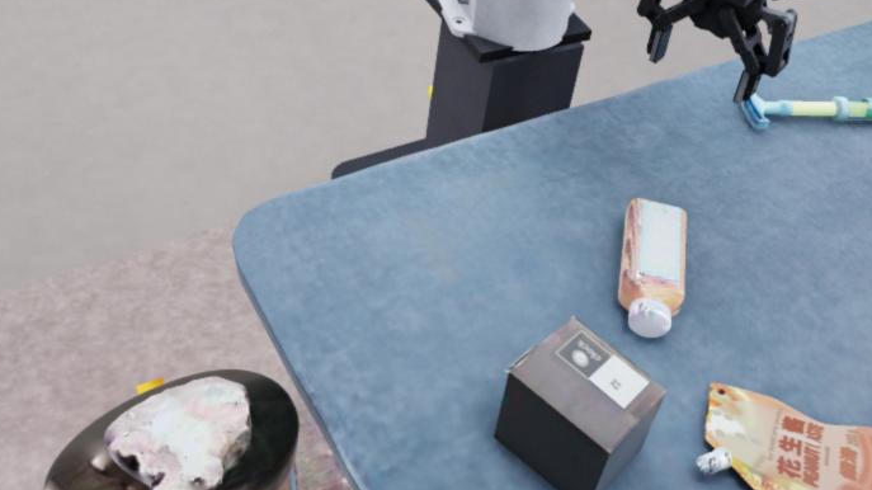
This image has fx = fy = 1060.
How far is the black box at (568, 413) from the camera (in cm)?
89.4
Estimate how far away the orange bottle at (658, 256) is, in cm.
106.0
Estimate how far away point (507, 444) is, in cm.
90.2
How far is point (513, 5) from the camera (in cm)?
133.3
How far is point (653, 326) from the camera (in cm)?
100.9
